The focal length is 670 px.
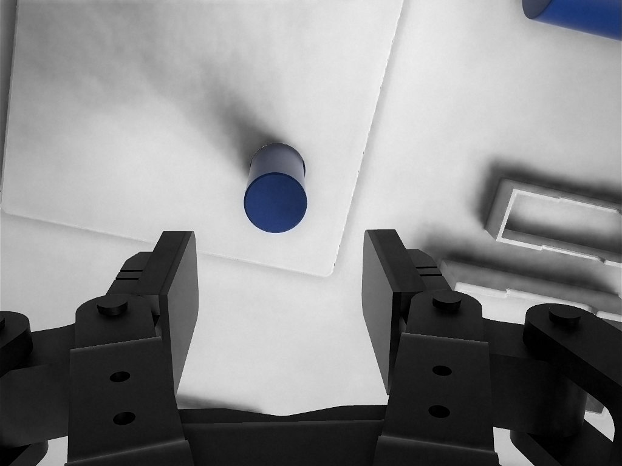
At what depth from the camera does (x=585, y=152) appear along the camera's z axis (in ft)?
0.723

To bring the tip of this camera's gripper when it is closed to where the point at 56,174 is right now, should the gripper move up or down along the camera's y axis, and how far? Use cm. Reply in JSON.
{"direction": "up", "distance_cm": 2.8}

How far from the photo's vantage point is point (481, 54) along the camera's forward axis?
209mm

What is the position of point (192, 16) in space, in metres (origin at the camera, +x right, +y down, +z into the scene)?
(-0.034, -0.061, 0.189)

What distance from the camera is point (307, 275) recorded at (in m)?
0.231

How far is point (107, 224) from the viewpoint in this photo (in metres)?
0.208

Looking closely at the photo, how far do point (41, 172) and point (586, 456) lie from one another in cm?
16.6

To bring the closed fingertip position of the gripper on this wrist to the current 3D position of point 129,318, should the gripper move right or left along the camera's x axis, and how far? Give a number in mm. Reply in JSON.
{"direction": "left", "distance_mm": 23}

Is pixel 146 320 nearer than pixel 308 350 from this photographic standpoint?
Yes

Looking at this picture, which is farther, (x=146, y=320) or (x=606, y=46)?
(x=606, y=46)

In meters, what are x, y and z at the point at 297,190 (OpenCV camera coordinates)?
(-0.003, -0.011, 0.170)

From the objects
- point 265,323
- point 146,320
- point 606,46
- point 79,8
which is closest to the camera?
point 146,320

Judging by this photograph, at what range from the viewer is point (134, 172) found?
20.3cm

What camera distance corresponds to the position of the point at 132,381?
0.271 feet

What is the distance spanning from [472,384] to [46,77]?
160 mm

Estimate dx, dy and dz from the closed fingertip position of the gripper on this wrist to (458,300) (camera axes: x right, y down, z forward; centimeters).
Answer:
(3.2, 0.1, -4.1)

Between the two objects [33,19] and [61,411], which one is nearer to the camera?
[61,411]

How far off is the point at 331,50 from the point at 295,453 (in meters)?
0.139

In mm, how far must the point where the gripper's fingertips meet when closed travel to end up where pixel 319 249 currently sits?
60

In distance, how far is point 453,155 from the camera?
0.718 ft

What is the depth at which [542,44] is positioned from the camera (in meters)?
0.208

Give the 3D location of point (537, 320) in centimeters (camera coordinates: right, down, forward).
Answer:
(3.7, 1.4, 10.9)

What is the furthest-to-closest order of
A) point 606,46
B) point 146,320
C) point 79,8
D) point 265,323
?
point 265,323 → point 606,46 → point 79,8 → point 146,320

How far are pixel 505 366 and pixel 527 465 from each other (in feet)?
0.571

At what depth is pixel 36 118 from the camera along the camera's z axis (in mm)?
197

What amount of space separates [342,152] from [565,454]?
0.385 ft

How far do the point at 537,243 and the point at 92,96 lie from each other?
0.147 meters
